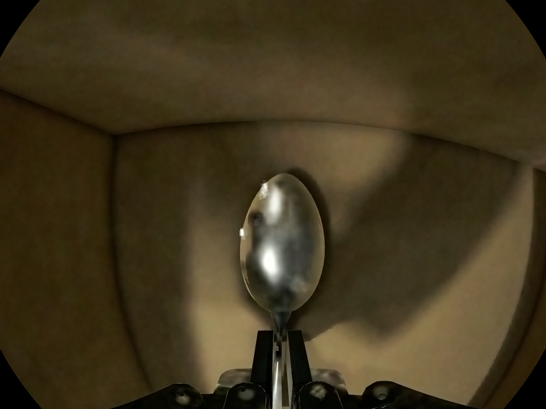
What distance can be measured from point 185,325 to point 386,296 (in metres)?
0.12

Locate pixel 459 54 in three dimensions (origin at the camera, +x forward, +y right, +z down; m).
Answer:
(0.030, 0.050, -0.040)

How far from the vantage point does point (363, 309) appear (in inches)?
3.96

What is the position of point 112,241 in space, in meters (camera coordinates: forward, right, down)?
(0.101, -0.097, 0.022)

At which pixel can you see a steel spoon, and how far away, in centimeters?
(275,269), 7.8 centimeters

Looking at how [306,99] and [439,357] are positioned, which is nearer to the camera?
[306,99]

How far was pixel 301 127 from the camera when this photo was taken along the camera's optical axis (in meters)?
0.10

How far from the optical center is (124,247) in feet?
0.33

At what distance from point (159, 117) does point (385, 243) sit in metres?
0.13

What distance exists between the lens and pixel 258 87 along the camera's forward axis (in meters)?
0.07

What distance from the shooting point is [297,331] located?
0.09m

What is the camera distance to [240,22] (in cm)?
3.5

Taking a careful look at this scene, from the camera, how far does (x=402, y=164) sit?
0.10 meters

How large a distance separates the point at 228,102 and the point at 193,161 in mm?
37

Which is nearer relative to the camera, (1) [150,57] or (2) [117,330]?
(1) [150,57]

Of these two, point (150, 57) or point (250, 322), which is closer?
point (150, 57)

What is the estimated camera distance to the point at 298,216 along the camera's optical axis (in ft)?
0.27

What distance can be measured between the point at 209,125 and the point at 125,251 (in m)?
0.09
